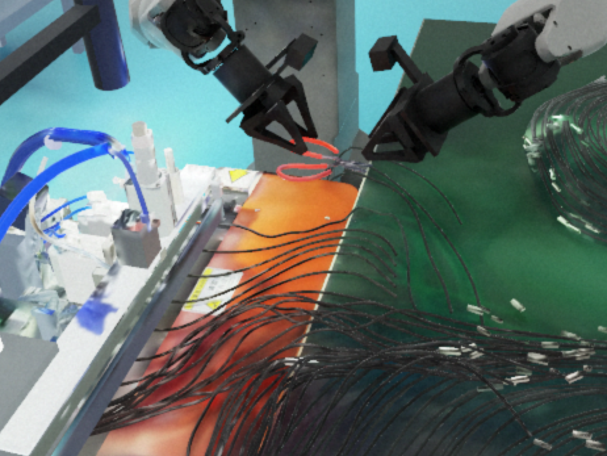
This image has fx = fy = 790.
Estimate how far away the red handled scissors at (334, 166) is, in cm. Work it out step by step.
True size: about 11.7 cm
Edge pixels: (280, 166), (372, 166)
Size in the image = 372 - 280 = 92 px
Depth = focal length * true size / size in the image = 790 * 11.7 / 92 = 100.5 cm
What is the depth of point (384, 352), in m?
0.81
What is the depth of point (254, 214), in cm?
107.4
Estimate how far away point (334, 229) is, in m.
1.04
